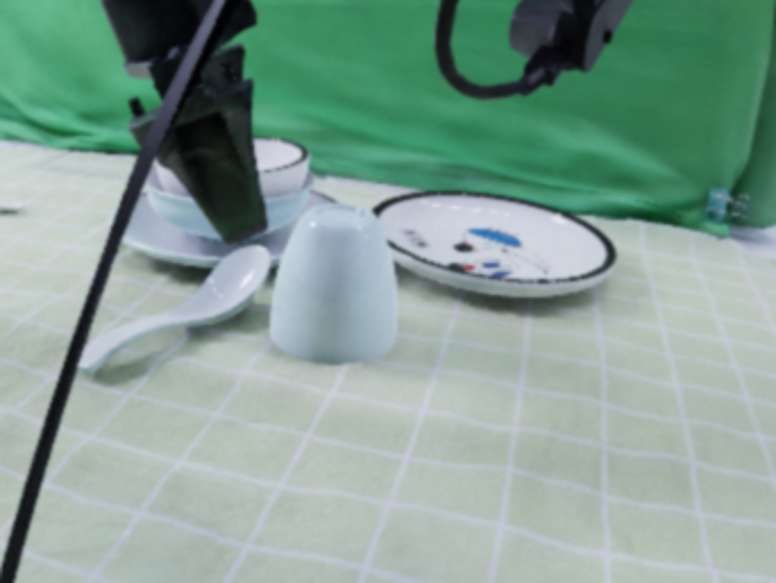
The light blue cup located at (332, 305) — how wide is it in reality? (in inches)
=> 2.6
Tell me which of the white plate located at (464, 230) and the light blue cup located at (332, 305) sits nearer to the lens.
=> light blue cup
